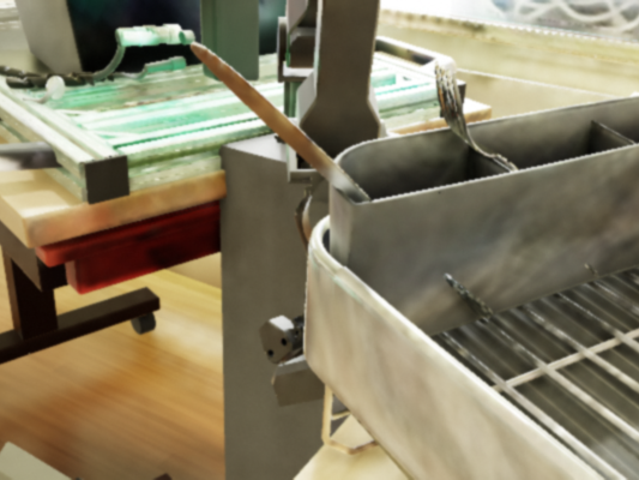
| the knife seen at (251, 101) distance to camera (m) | 0.293 |
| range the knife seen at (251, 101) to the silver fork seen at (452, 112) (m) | 0.129 |
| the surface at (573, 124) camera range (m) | 0.456 |
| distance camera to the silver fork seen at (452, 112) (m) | 0.382 |
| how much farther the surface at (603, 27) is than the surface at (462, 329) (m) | 1.057 |
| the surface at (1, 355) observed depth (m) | 1.801 |
